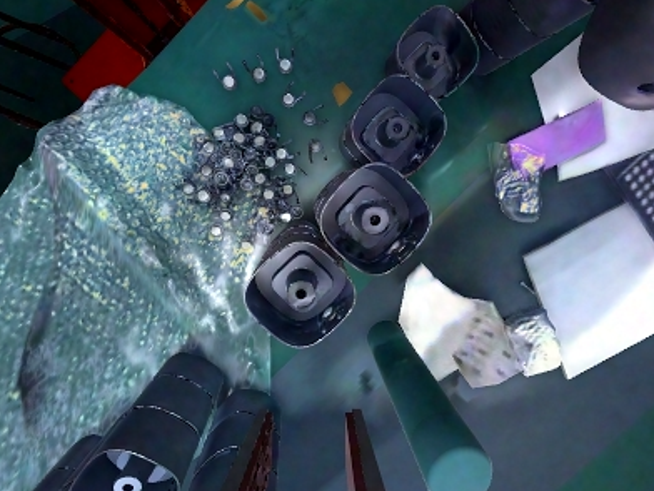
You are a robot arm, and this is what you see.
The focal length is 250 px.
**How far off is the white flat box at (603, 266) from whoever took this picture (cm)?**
Looks like 38.6 cm.

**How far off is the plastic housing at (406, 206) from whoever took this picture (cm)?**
Looks like 24.6 cm.

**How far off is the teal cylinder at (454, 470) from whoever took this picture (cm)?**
Looks like 20.4 cm.

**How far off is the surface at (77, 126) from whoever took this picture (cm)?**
Looks like 26.8 cm.

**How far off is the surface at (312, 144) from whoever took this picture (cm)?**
Looks like 29.8 cm.

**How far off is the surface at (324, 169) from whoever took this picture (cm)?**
Looks like 31.2 cm.

